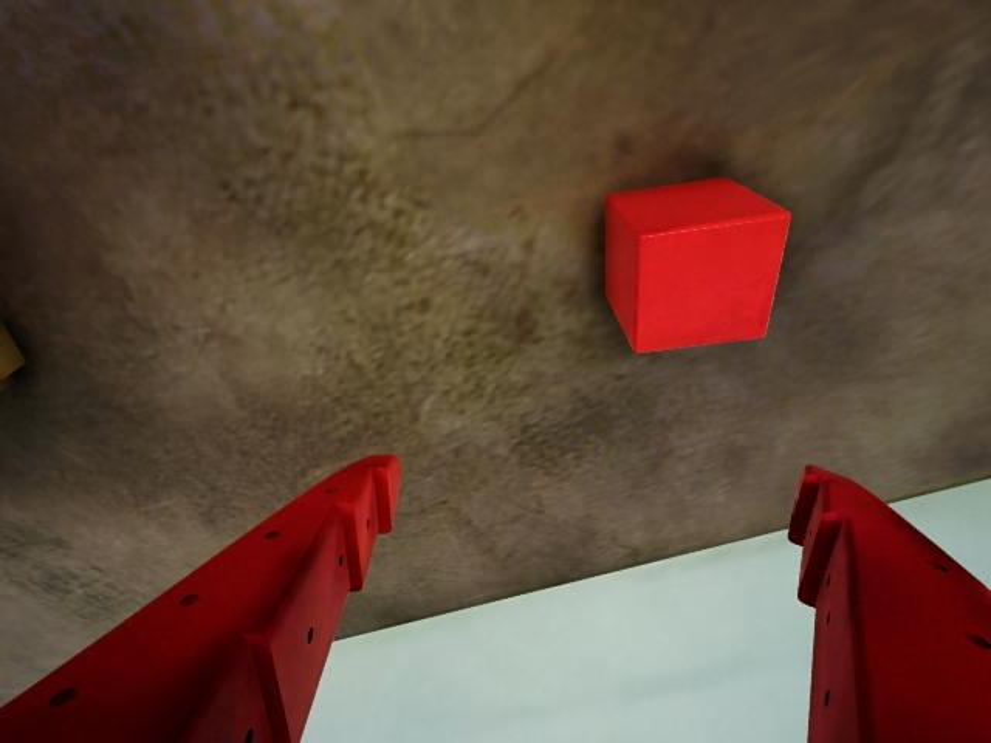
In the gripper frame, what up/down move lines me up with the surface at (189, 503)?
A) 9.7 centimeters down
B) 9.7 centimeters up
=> A
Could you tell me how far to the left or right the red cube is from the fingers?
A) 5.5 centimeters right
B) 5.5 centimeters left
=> A
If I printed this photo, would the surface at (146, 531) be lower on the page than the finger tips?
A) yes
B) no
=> A
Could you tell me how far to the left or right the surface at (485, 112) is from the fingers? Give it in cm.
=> 0.4 centimeters left.
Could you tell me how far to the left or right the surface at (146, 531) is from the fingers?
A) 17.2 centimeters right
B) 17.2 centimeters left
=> B
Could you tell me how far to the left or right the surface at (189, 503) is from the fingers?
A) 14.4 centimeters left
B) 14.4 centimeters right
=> A
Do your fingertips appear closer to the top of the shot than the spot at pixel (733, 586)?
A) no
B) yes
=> B
